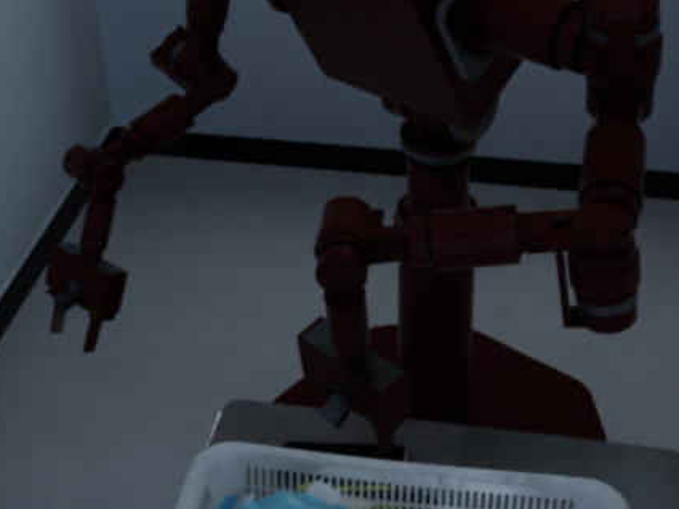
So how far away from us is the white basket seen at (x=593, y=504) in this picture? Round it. Around 5 ft.
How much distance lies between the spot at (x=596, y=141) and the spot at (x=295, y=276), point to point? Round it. Around 6 ft.
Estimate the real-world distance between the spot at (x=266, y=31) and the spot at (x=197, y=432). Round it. Around 4 ft.
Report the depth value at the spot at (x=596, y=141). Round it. Around 5 ft.
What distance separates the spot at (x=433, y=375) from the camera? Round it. Around 8 ft.
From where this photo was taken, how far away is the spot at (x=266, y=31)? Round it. Around 12 ft.
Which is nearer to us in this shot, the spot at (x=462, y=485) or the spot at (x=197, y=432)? The spot at (x=462, y=485).
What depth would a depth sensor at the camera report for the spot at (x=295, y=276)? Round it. Around 11 ft.
